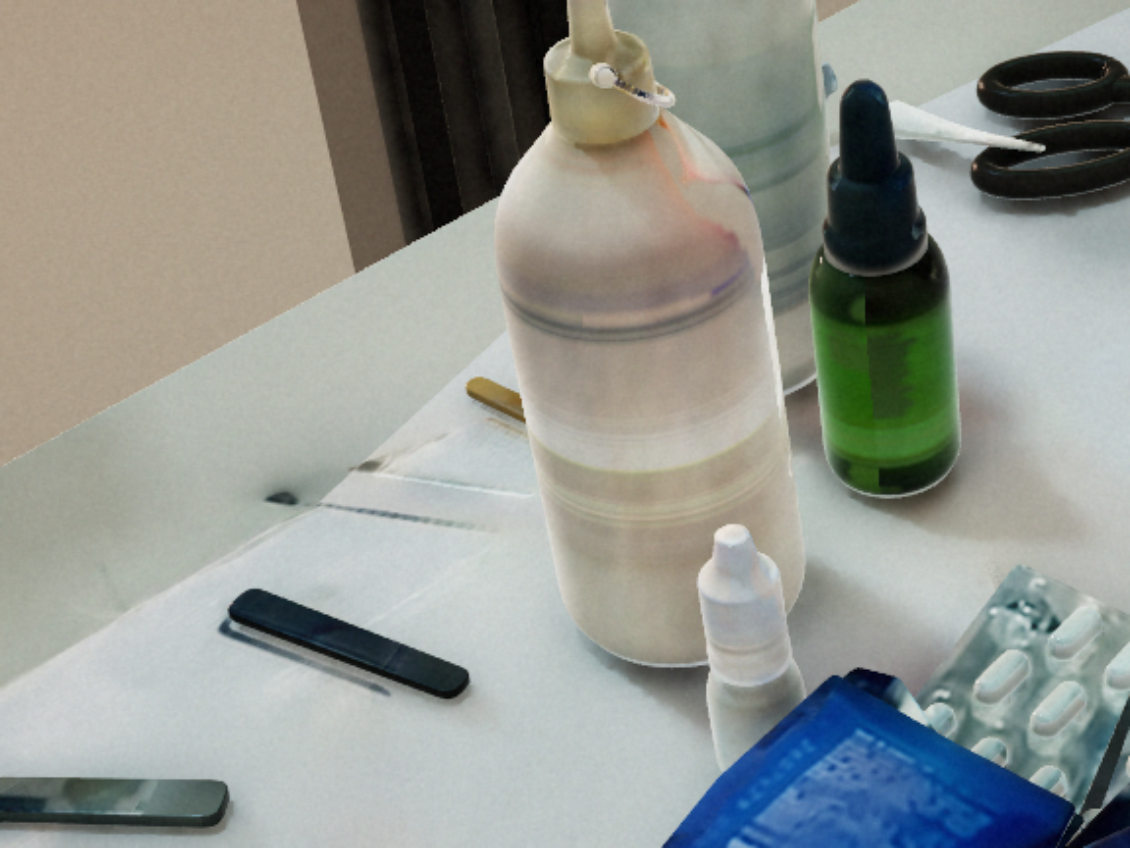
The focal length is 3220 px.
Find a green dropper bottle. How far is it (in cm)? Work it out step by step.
Position in the image: (891, 342)
Edge pixels: (816, 374), (955, 362)
Apparent span = √((955 - 816)² + (374 - 362)²) = 140 px
Real span ≈ 3.5 cm
Depth = focal length × real span / apparent span = 3220 × 3.5 / 140 = 80.5 cm
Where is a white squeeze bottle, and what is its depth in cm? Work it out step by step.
Position in the image: (611, 273)
Edge pixels: (523, 408), (780, 371)
Apparent span = √((780 - 523)² + (408 - 371)²) = 260 px
Real span ≈ 6.1 cm
Depth = focal length × real span / apparent span = 3220 × 6.1 / 260 = 75.5 cm
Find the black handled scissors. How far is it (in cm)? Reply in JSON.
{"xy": [985, 173], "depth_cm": 93.0}
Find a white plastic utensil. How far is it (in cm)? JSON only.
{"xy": [923, 126], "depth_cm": 95.1}
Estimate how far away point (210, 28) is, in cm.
257.1
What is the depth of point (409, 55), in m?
1.43
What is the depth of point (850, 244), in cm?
79.1
